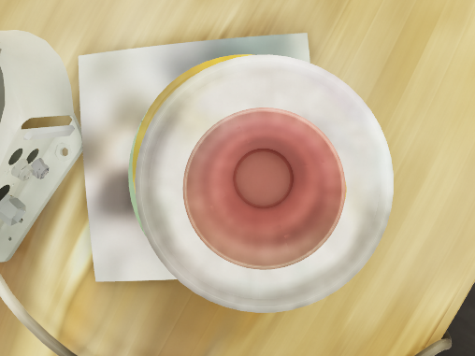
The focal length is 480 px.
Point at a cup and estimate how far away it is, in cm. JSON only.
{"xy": [278, 178], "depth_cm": 37.8}
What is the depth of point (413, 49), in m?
0.401
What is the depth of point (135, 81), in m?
0.391
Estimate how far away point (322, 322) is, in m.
0.412
